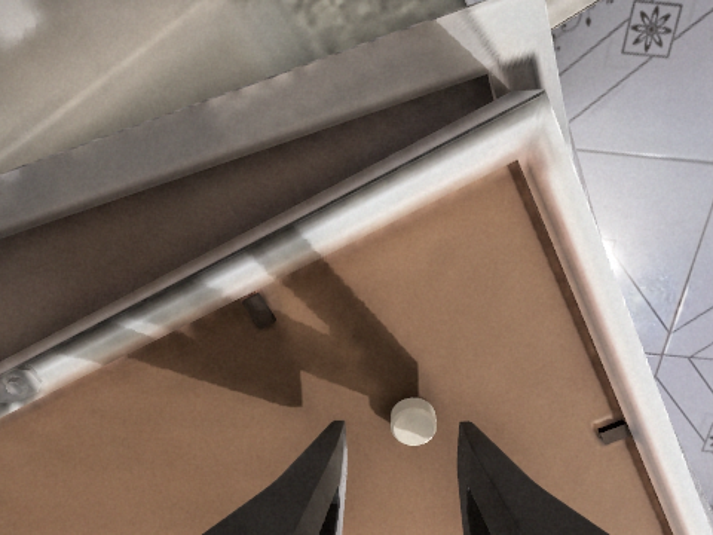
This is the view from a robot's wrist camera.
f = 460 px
Lining my fingers up with the spot at pixel (183, 297) takes a sideways move of 0.051 meters left.
The end effector points straight at the spot at pixel (467, 415) after shifting 0.017 meters right and 0.001 meters up.
Aiming the end effector at the spot at pixel (183, 297) requires, in the camera image, a move up.
